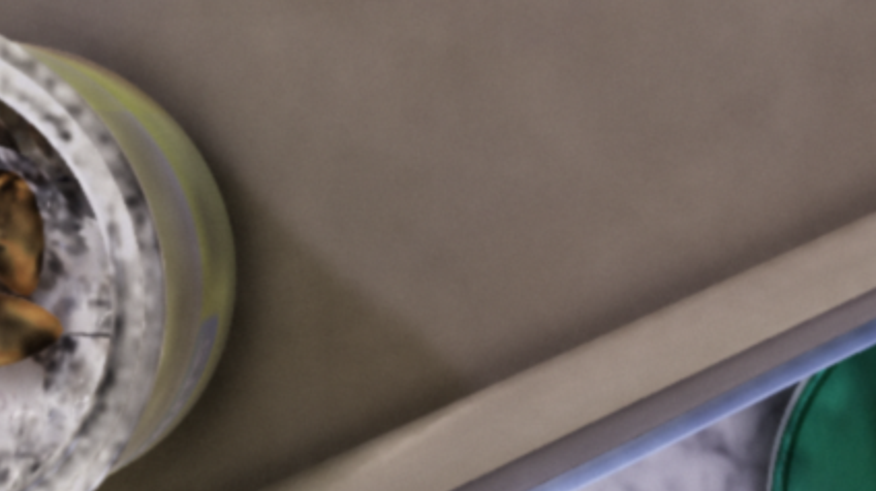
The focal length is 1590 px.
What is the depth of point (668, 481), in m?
0.30
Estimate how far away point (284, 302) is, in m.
0.30
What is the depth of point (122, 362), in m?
0.24
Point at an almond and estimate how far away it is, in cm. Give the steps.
Position in the image: (25, 326)
Endpoints: (5, 293), (5, 364)
Size in the image = 364 - 293 = 71 px
Real size ~ 1.2 cm
Depth = focal length * real size / size in the image = 1590 * 1.2 / 71 = 26.9 cm
